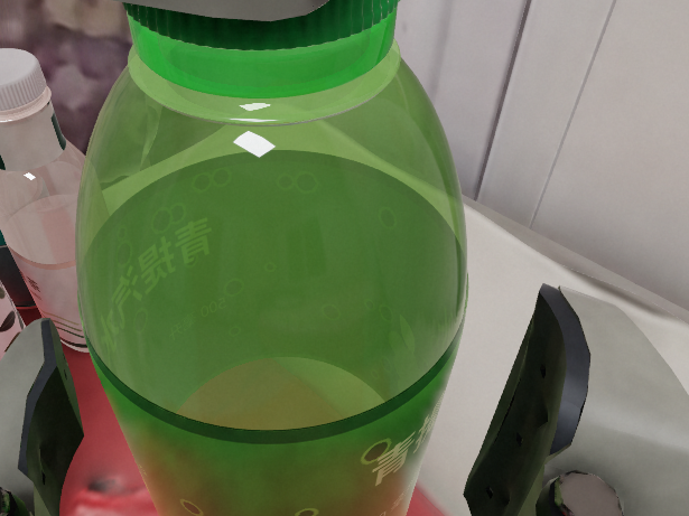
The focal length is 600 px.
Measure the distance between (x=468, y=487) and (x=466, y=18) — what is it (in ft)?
1.549

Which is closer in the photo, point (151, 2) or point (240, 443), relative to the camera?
point (151, 2)

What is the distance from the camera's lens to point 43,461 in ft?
0.324

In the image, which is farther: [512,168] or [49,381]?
[512,168]

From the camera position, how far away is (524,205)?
22.80 inches

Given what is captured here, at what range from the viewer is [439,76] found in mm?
574

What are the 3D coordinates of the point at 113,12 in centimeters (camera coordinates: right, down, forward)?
(-29.9, -31.5, 77.1)

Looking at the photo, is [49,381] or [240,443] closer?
[240,443]

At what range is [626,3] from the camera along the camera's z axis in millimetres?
443

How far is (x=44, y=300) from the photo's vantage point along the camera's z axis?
0.374 metres

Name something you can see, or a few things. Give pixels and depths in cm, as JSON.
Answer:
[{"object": "green bottle", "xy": [328, 167], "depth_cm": 6.5}]

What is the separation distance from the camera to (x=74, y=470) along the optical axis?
353 mm

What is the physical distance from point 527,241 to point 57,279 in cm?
37.2

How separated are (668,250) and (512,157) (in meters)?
0.149

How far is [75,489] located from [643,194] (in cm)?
47.0

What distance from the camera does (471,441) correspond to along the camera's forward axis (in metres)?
0.385

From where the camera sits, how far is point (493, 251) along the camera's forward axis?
1.674 ft

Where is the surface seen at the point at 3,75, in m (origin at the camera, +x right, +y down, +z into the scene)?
(-0.165, -0.088, 0.285)
